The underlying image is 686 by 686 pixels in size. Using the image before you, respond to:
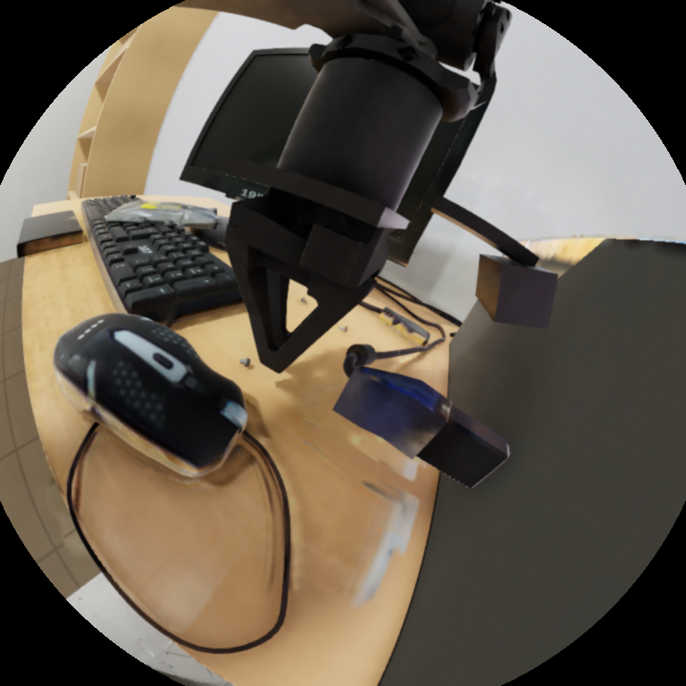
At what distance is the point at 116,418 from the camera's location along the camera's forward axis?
0.231 ft

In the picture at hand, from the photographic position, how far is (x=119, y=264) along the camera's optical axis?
5.95 inches

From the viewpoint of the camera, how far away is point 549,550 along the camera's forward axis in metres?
0.04

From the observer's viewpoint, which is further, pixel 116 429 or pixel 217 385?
pixel 217 385

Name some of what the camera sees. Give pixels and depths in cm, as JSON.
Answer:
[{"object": "blue block", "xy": [380, 397], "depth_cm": 10.1}, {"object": "flat black box", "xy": [71, 234], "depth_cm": 16.3}, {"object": "black power cord", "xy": [387, 314], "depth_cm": 30.5}, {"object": "black mouse cord", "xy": [279, 622], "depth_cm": 5.0}, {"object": "silver antistatic bag", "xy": [158, 212], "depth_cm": 24.5}, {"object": "black cable", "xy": [366, 352], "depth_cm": 15.2}]

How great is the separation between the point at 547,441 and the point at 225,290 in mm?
222

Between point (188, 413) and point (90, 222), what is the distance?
1.131 ft

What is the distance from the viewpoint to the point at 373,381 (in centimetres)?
10.2

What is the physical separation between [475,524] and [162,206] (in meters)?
0.43

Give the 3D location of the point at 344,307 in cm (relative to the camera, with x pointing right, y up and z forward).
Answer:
(0.1, 1.3, 9.6)

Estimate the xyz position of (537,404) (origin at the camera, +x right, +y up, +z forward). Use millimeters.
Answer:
(84, -26, 89)

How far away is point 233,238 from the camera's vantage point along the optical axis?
95 millimetres

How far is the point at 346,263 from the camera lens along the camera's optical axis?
75mm

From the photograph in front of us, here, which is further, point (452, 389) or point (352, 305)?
point (452, 389)

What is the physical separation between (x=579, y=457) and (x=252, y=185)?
450 millimetres

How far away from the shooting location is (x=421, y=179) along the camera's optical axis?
0.920 feet

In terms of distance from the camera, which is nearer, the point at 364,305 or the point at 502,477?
the point at 502,477

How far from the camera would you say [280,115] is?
0.30m
